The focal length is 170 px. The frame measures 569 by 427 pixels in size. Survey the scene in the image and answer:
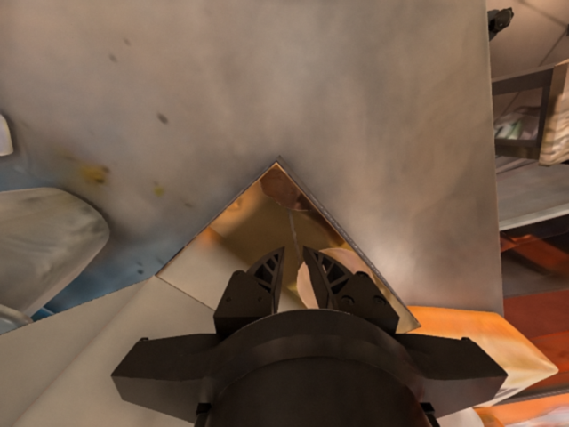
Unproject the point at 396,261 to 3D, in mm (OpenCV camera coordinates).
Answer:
(128, 54, 189)

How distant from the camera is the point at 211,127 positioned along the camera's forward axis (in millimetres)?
129

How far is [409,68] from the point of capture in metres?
0.11

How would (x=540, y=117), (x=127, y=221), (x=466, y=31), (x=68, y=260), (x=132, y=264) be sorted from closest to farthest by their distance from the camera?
(x=466, y=31)
(x=68, y=260)
(x=127, y=221)
(x=132, y=264)
(x=540, y=117)

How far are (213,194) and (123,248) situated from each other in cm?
12.7

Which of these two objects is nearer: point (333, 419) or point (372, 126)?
point (333, 419)

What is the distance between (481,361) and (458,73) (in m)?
0.17

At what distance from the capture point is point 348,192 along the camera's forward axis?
153mm

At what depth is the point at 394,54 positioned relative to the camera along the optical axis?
0.11 metres

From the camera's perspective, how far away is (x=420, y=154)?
138mm

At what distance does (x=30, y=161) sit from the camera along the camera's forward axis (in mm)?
140

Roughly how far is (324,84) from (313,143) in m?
0.04

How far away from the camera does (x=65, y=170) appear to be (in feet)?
0.47

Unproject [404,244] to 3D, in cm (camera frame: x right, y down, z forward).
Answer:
(13.0, 3.3, 17.9)

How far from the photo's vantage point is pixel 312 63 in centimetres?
11.2

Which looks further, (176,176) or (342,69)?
(176,176)

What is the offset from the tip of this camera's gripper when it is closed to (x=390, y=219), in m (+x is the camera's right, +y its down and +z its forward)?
(0.096, -0.024, 0.005)

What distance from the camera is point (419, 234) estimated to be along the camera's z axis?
17.3 cm

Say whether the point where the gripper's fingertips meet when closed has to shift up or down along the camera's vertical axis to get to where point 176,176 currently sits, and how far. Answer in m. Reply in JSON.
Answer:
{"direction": "up", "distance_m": 0.063}

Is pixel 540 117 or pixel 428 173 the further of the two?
pixel 540 117

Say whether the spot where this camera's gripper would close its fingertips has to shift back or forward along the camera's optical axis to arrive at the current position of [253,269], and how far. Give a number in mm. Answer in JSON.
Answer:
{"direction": "back", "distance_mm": 46}

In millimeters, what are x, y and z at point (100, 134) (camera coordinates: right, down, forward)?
(-145, -62, 131)

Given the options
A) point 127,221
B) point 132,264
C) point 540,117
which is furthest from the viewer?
point 540,117

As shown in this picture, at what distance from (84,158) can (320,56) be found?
202 millimetres

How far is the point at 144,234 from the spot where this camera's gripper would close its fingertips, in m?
0.16

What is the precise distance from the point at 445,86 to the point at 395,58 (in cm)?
4.3

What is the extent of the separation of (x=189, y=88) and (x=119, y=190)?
11.3cm
